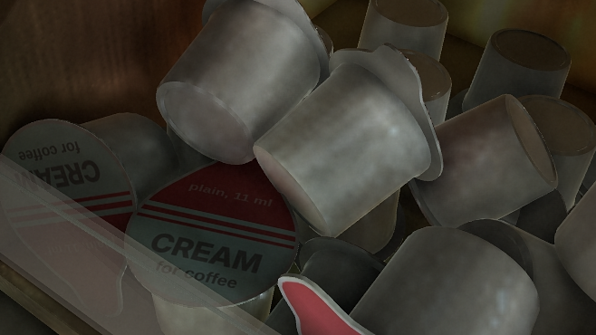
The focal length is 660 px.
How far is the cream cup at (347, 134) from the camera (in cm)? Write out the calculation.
Real span ≈ 2.7 cm
Edge pixels: (319, 85), (385, 198)
Span in the image = √((385 − 319)² + (198 − 85)²) = 131 px
Depth = focal length × real span / span in the image = 660 × 2.7 / 131 = 13.6 cm
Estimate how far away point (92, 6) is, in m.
0.148
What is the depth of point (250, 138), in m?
0.136
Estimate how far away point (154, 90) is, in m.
0.181
